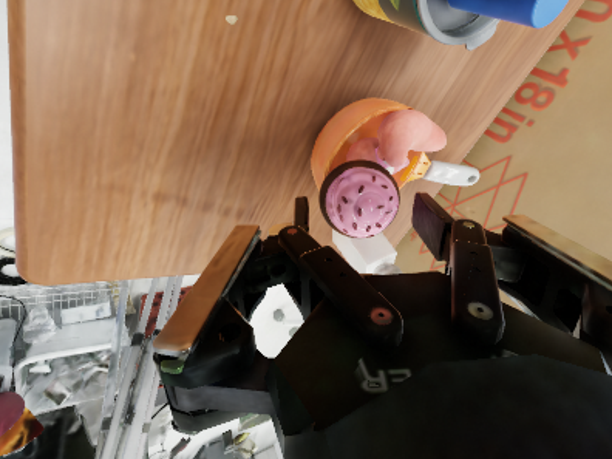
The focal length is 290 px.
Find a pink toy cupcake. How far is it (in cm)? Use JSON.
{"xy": [357, 214], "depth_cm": 16.4}
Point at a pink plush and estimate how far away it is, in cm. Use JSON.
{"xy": [405, 129], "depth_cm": 17.2}
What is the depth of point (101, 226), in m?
0.176
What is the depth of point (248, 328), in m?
0.077
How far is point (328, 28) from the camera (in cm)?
16.4
